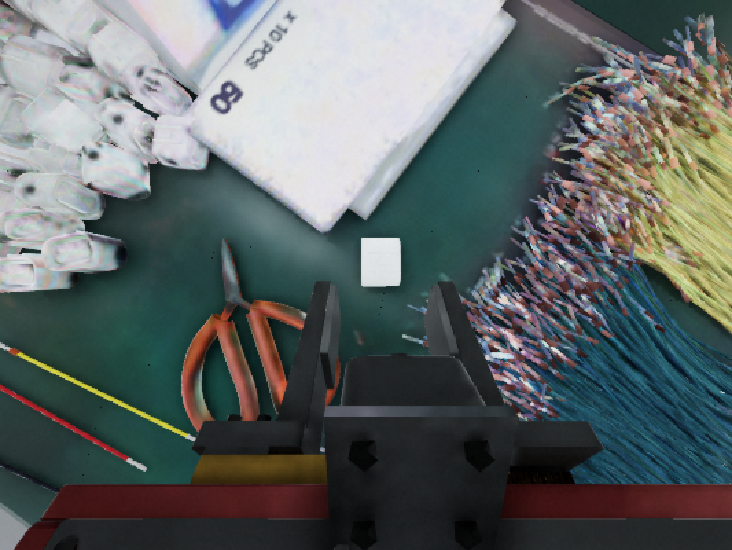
[request] What's the straight distance from the white plastic block at (375, 256) over to the point at (295, 25) (centimeters)? Roughly is fine.
[reply] approximately 15 centimetres
[request] What's the straight distance from the point at (78, 204) over to the point at (264, 44) (centimeters)? Roughly is fine.
[reply] approximately 15 centimetres
[request] What's the straight distance from the point at (637, 527) over to the point at (458, 329) (centimeters)? Roughly is fine.
[reply] approximately 6 centimetres
[request] What's the straight distance from the point at (718, 171) over to the point at (658, 238) (centimeters)? Roughly is fine.
[reply] approximately 6 centimetres
[request] distance camera the white plastic block at (375, 256)
Give it in centimeters. Roughly is fine.
[reply] approximately 16 centimetres
[request] What's the depth of the point at (458, 329) in this frame (centimeters)? Roughly is fine.
[reply] approximately 10 centimetres
